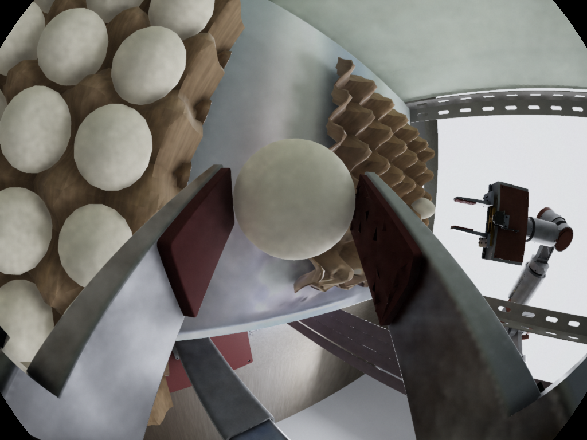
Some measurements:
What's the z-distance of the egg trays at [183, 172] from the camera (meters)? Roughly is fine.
Maybe 0.14 m.
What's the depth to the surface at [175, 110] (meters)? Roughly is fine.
Its depth is about 0.10 m.
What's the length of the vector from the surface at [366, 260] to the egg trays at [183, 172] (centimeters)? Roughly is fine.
Straight line: 13 cm.
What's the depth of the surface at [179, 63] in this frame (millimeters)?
That's 88 mm.
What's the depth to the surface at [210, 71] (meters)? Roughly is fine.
0.12 m.
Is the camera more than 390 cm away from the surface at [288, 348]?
nope
